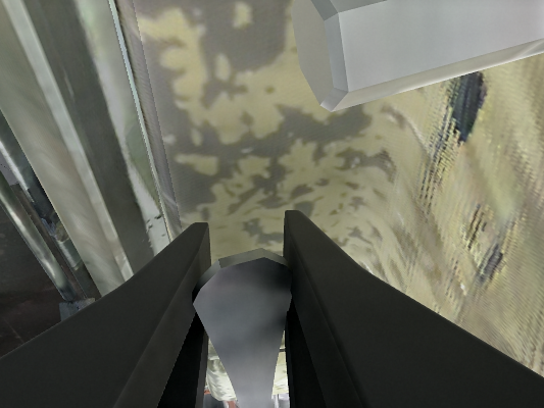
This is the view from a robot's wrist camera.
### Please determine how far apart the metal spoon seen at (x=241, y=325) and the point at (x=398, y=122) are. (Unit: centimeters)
About 7cm.

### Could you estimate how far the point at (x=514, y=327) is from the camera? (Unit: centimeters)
About 15cm.

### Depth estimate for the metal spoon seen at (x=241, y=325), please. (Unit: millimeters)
About 90mm.

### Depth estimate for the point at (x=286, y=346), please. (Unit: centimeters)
About 9cm.

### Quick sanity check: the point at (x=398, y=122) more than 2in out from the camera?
Yes.

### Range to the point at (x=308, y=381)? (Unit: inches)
About 3in.

